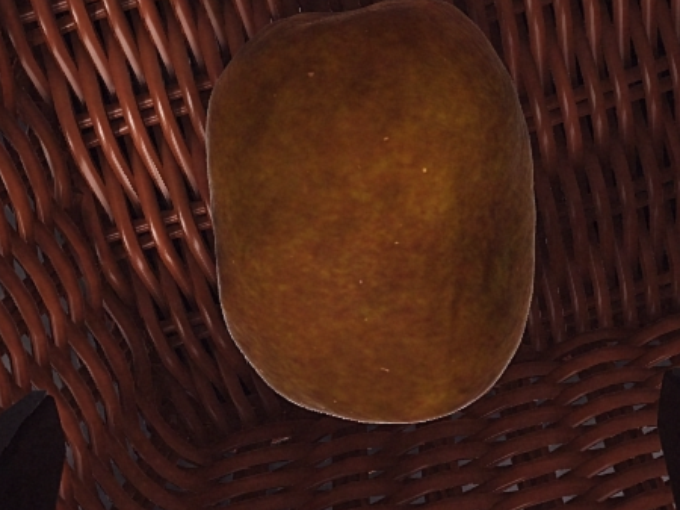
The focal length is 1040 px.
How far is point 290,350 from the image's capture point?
0.17m

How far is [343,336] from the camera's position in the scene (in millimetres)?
161

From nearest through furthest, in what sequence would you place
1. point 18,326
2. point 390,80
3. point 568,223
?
point 390,80
point 18,326
point 568,223

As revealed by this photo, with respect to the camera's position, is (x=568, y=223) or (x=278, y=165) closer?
(x=278, y=165)

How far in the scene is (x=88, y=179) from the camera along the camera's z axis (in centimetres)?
19.6

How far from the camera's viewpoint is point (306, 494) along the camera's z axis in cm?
20.7

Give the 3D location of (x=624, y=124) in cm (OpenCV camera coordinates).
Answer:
(5.5, -2.5, 19.9)

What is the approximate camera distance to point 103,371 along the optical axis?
0.20 m

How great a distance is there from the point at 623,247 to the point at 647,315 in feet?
0.05

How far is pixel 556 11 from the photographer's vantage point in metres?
0.19

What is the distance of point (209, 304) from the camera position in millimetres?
206

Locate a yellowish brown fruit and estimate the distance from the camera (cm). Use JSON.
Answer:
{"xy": [302, 136], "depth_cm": 15.1}

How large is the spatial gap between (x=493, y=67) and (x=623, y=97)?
4.6 centimetres

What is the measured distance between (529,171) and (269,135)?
0.05 meters

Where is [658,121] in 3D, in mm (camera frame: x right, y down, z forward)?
(62, -26, 200)

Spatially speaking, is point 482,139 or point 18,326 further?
point 18,326

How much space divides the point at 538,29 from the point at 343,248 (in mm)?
64

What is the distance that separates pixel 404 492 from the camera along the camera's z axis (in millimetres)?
202
